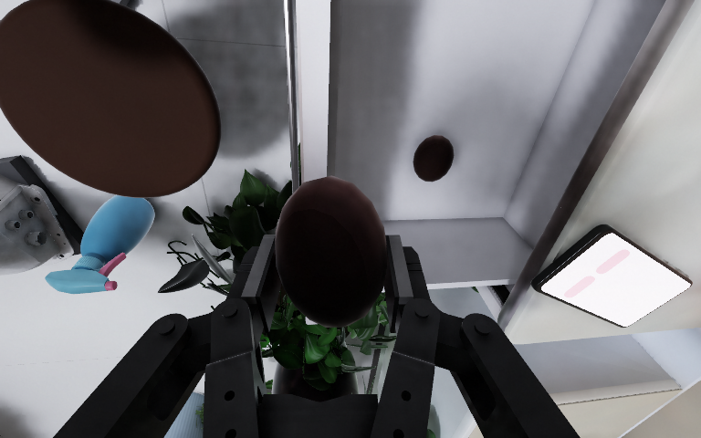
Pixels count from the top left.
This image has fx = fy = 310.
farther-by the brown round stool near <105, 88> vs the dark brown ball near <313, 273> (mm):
216
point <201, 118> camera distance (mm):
361
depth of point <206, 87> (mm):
348
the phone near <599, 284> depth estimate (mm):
282
